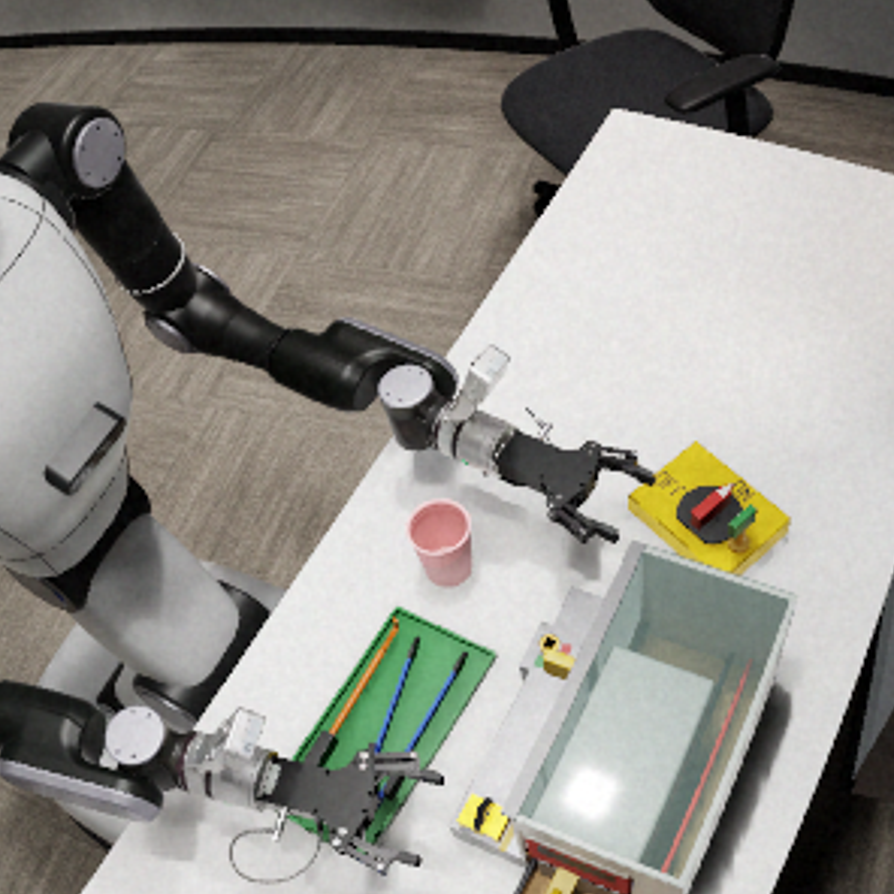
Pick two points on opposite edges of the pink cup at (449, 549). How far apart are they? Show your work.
True size ≈ 9.8 cm
Endpoints: (423, 501), (466, 579)
Size in the image = sqrt((466 - 423)^2 + (579 - 501)^2) = 89 px
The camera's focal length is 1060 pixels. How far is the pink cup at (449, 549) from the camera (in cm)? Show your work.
Distance from the camera = focal length * true size / size in the image = 1060 * 9.8 / 89 = 116.7 cm
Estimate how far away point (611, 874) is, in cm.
80.7
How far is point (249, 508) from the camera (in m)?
2.217
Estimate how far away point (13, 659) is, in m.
2.112
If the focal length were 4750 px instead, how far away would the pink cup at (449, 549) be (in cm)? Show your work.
Distance from the camera = focal length * true size / size in the image = 4750 * 9.8 / 89 = 523.0 cm
